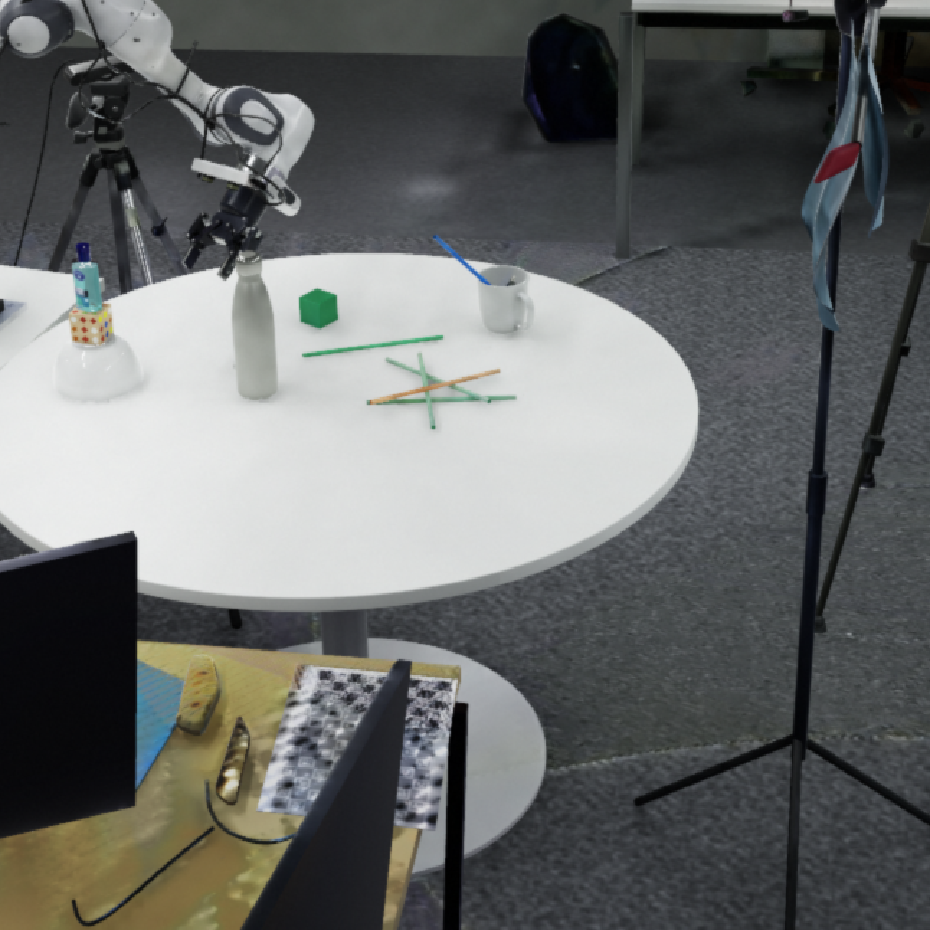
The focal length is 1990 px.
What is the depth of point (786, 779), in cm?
353.3
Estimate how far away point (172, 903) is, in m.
2.240
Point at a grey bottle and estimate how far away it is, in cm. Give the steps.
Pixel: (246, 350)
Edge pixels: (233, 337), (274, 334)
Span in pixels = √((274 - 233)² + (337 - 334)²) = 41 px
Real span ≈ 6.8 cm
Distance = focal length · real span / span in pixels = 1990 · 6.8 / 41 = 330.0 cm
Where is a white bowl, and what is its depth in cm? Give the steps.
Pixel: (78, 362)
Edge pixels: (53, 375), (139, 361)
Span in pixels = √((139 - 53)² + (375 - 361)²) = 87 px
Real span ≈ 14.7 cm
Distance = focal length · real span / span in pixels = 1990 · 14.7 / 87 = 336.2 cm
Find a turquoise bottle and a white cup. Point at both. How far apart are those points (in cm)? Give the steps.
Turquoise bottle: pixel (84, 274), depth ≈ 329.6 cm
White cup: pixel (510, 310), depth ≈ 346.7 cm
Difference in the image plane ≈ 71.8 cm
Depth difference = 346.7 - 329.6 = 17.1 cm
Distance = √(difference in the image plane² + depth difference²) = √(71.8² + 17.1²) = 73.8 cm
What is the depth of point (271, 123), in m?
3.311
